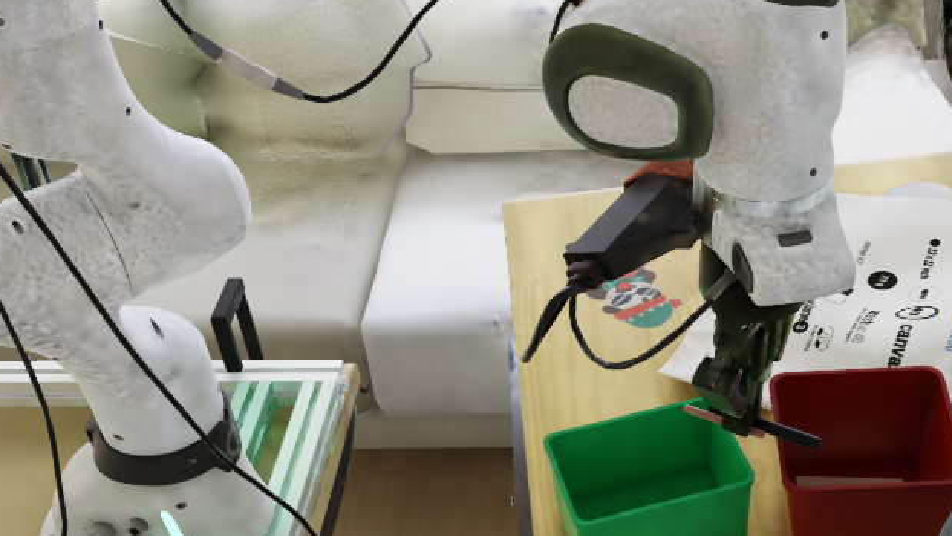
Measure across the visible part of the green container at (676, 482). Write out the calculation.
Physical size ≈ 15.4 cm
Edges: (558, 512), (749, 464)
Apparent size = √((749 - 558)² + (512 - 464)²) = 197 px
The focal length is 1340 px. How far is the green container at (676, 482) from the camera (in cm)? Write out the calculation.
Depth = focal length × physical size / apparent size = 1340 × 15.4 / 197 = 104.8 cm
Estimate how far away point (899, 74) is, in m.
2.367
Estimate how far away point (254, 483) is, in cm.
115.8
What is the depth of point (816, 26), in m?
0.744
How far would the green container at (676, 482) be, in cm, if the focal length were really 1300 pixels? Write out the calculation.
Depth = focal length × physical size / apparent size = 1300 × 15.4 / 197 = 101.6 cm
